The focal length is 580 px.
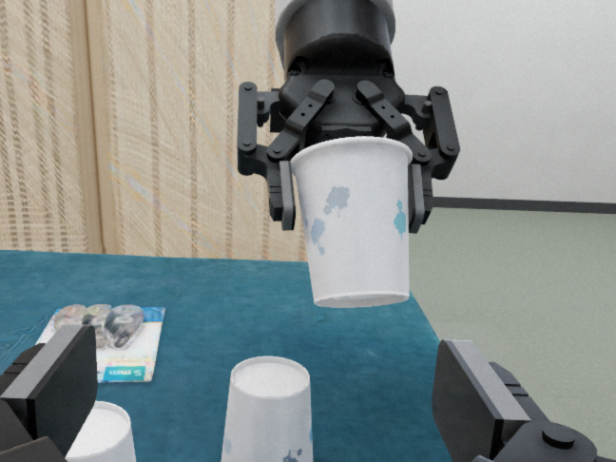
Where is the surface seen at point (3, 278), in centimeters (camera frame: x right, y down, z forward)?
(-41.1, 6.4, 75.5)

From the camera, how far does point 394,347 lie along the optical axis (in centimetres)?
63.4

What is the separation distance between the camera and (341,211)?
12.52 inches

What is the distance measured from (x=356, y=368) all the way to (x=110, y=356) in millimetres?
245

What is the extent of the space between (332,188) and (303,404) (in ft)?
0.49

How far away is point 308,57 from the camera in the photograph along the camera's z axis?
384mm

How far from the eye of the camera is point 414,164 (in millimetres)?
354

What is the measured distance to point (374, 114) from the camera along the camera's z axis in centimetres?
37.1

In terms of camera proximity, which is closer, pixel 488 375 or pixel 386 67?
pixel 488 375

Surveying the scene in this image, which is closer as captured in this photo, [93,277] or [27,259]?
[93,277]

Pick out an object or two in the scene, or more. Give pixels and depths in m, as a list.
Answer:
- white paper cup [336,208]: 0.319 m

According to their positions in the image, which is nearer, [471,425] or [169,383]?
[471,425]

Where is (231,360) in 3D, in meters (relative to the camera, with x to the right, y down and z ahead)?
(-0.077, 0.131, 0.582)

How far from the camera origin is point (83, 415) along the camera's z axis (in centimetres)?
13.4

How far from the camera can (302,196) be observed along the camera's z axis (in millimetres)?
339

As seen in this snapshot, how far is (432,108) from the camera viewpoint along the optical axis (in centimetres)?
38.2

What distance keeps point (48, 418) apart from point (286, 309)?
0.60 meters

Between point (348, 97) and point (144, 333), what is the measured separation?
0.37 metres
